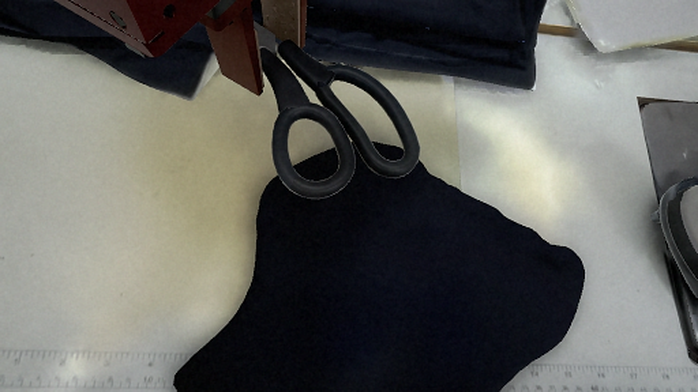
Prompt: Find the distance between the black handled scissors located at <280, 79> and the camera. A rough figure will do.
Response: 8in.

Prompt: I want to know how far pixel <3, 385> is from the black handled scissors located at <280, 79>. A rough figure will do.
Response: 10in.

Prompt: Pixel <446, 221> is how far from the camera? A rough figure will do.
Response: 12in.

